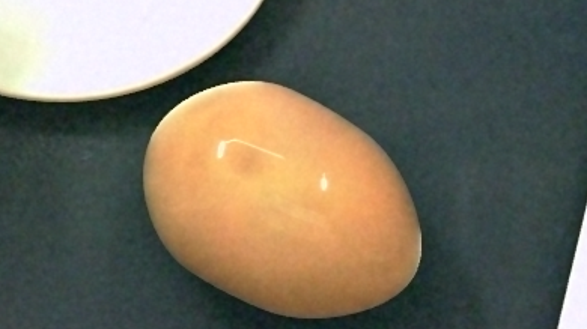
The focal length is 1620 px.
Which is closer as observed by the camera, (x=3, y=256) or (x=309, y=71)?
(x=3, y=256)

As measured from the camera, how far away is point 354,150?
0.31 meters

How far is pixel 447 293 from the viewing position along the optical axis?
341 mm

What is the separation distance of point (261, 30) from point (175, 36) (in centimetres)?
2.2

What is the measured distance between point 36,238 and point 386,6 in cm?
9.7

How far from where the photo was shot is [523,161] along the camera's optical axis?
35.7 centimetres

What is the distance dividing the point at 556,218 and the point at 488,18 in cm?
5.3

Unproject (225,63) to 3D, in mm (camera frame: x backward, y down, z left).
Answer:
(-365, -23, 15)

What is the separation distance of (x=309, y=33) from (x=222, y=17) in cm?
2.3

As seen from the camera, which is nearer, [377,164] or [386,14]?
[377,164]

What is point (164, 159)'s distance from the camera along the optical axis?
314 mm

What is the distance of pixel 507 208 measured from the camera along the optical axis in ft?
1.15

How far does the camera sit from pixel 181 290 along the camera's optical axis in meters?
0.34

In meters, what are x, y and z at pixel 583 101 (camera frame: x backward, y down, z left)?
(-0.366, -0.014, -0.066)

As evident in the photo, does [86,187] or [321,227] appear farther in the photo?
[86,187]

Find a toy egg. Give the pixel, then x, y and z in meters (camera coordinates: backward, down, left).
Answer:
[300, 190], at (-0.304, 0.005, -0.001)

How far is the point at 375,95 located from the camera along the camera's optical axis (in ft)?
1.19

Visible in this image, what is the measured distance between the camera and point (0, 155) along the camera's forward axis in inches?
13.79
